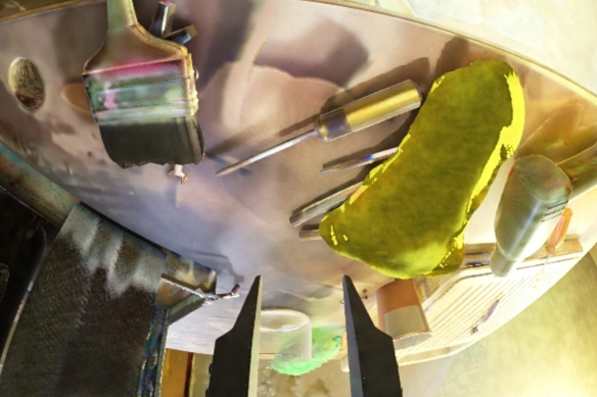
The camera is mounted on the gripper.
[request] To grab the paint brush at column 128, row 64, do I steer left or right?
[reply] Left
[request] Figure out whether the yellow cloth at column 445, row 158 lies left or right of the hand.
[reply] Right
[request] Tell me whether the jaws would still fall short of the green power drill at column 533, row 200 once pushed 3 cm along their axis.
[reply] Yes
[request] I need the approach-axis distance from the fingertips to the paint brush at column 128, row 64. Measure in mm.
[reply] 79 mm
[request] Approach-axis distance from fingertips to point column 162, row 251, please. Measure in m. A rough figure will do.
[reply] 0.11 m
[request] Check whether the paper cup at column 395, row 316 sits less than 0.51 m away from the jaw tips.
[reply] Yes
